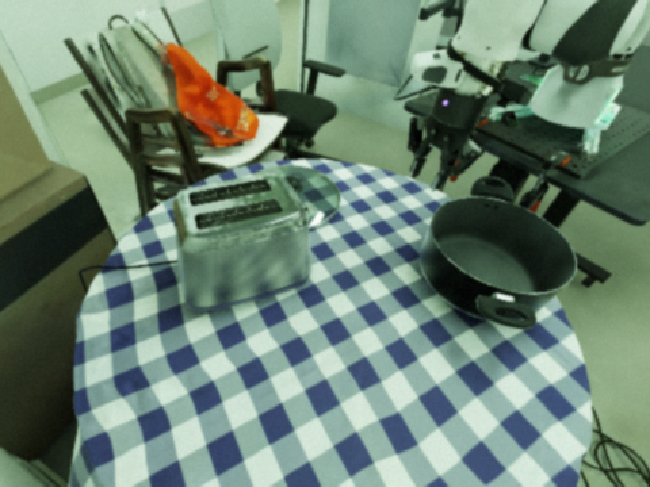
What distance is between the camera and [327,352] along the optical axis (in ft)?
2.01

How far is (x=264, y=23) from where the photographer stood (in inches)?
71.65

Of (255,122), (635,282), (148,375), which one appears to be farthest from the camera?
(635,282)

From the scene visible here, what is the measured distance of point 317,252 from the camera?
771mm

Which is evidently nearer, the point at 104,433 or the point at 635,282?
the point at 104,433

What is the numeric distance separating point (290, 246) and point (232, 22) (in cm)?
151.1

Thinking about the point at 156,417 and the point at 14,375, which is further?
the point at 14,375

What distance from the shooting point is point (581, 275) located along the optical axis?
185.9cm

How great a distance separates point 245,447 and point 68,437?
1.01 meters

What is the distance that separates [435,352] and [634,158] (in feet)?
2.29

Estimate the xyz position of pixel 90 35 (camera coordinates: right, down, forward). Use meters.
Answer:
(-0.815, -0.720, 1.165)

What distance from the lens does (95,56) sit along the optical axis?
1178 millimetres

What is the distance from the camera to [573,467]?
0.54 metres

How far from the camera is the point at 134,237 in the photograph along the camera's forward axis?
74.7 cm

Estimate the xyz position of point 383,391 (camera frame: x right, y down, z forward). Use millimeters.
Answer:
(89, 232, 579)

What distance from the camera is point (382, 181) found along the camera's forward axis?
3.181ft

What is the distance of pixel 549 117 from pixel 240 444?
94.4cm
